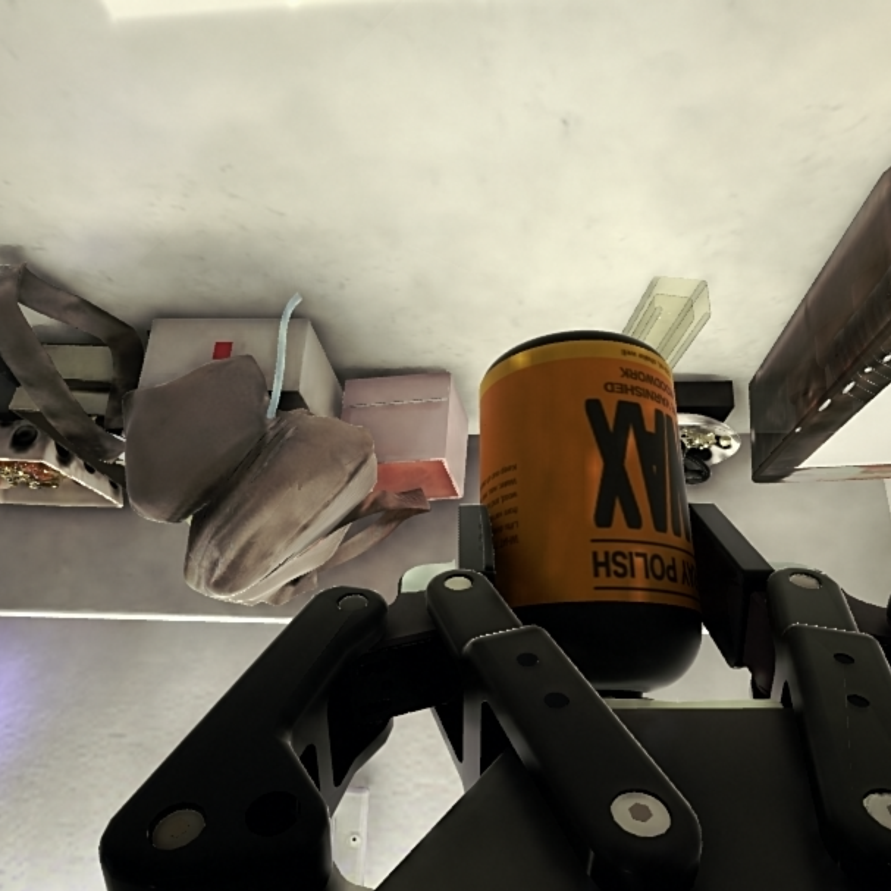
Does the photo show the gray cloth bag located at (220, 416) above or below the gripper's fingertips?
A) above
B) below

A)

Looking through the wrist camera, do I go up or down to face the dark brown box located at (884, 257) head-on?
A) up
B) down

A)

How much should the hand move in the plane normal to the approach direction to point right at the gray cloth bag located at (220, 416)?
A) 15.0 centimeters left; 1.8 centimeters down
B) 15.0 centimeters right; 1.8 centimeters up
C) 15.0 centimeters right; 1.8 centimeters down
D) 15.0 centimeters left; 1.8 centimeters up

A)

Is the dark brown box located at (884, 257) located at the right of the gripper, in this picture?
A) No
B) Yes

B)

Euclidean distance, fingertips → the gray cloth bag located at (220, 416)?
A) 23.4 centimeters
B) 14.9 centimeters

A)

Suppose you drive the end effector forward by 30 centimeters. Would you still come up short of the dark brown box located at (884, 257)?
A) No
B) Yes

A)

